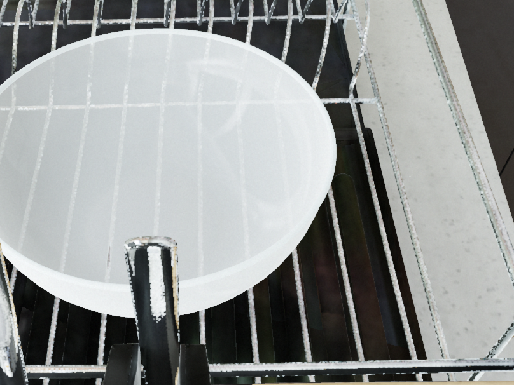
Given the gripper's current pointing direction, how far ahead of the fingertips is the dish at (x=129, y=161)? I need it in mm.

233 millimeters

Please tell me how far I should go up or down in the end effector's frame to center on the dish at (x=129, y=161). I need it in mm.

up by 8 millimeters

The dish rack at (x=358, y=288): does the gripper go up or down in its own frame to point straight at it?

down

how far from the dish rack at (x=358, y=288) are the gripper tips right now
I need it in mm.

221 millimeters

